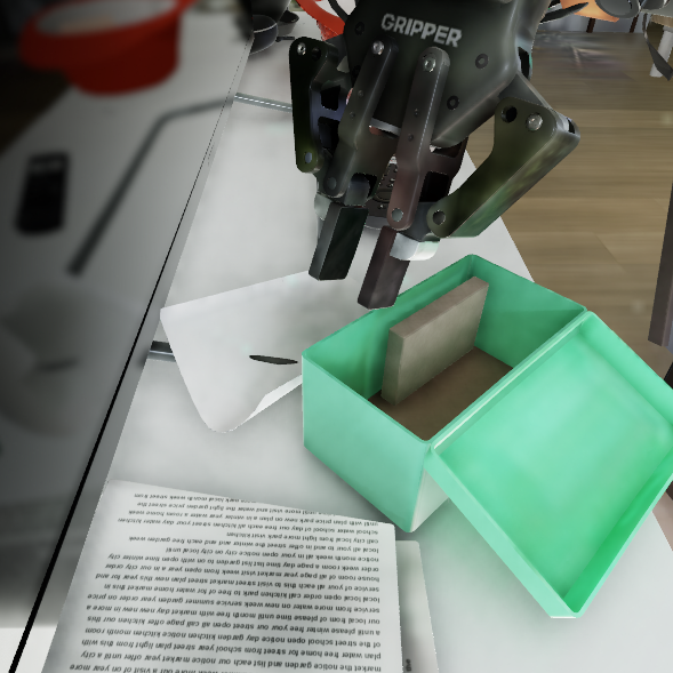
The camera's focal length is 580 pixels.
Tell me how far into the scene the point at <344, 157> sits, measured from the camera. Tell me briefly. I'd estimate 25.2 cm.
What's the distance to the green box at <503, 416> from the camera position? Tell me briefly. 26.9 cm, roughly.
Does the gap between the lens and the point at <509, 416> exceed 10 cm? Yes
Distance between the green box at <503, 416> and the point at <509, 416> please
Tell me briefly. Approximately 0.3 cm.
